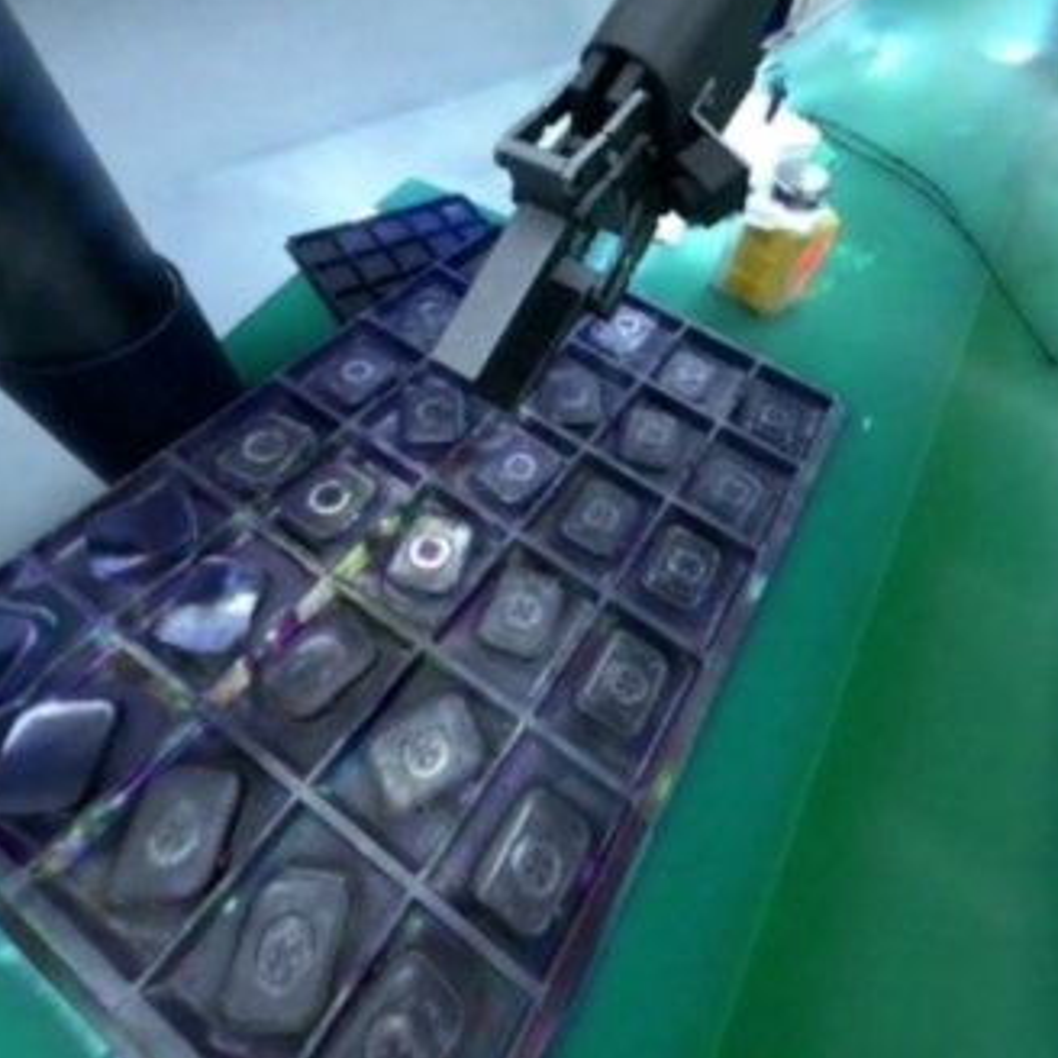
[request] If I drew a straight line from the rounded square block at <530, 856> to the compartment tray at <140, 1011>, how long would it be, in metres?
[reply] about 0.142 m
[request] need width of the grey module at <208, 624>
Measure in metres.
[reply] about 0.041 m
[request] Which is closer: the compartment tray at <140, 1011>, the grey module at <208, 624>?
[reply] the compartment tray
[request] What does the rounded square block at <530, 856> measure across, in metres?
[reply] about 0.040 m
